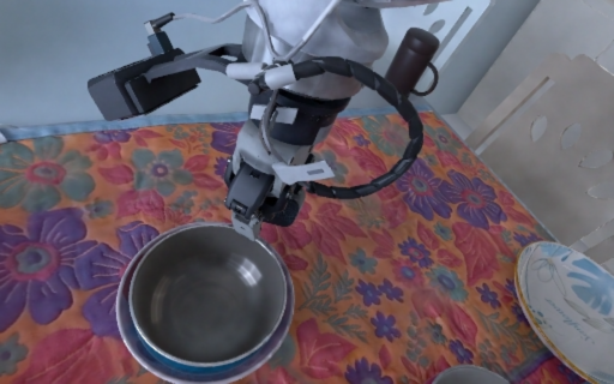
What's the length of the vector from the dark flask @ 398,70 to pixel 103,325 (centimeters)? Round it. 62
Can you estimate how far the bowl @ 188,306 is from pixel 229,214 (centimeters)? Round it. 13
From the camera, how far is the dark flask @ 398,70 (centimeters)? Round it. 68
Which is closest to the camera between pixel 452,381 and pixel 474,317? pixel 452,381
Which one is closer up, the bowl @ 188,306 or pixel 549,126? bowl @ 188,306
Could you tell me how far apart pixel 549,126 and pixel 474,317 really are (centimeters)? Round it. 55
